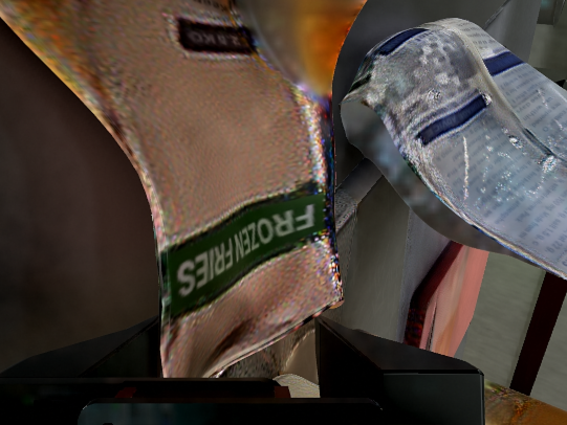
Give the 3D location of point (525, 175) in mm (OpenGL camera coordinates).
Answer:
(136, 21, -311)

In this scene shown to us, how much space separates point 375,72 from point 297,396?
18.5 centimetres

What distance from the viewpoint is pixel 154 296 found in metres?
0.213

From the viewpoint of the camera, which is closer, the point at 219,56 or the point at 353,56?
the point at 219,56

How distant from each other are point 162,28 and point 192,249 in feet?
0.225

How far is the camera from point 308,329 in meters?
0.326

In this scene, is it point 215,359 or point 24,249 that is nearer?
point 24,249

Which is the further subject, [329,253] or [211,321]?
[329,253]

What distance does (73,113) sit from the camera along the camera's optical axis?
0.155 metres

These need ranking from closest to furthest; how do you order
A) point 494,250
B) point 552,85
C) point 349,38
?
point 494,250
point 349,38
point 552,85

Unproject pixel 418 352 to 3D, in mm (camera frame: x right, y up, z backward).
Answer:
(30, -32, -123)

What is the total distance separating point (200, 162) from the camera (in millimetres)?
173

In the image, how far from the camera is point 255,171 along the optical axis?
8.35 inches

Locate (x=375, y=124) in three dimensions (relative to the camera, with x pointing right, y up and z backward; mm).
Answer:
(55, 53, -325)

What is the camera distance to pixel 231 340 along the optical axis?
201 millimetres

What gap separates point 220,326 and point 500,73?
25.8 centimetres

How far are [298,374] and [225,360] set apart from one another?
14.2cm

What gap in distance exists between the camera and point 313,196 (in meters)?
0.242

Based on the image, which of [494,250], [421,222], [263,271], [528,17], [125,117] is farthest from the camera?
[528,17]

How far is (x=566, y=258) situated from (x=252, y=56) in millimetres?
179

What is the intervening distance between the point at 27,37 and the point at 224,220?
0.087 m

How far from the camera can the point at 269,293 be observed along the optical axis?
0.222m

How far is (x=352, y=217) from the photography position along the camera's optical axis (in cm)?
33.9
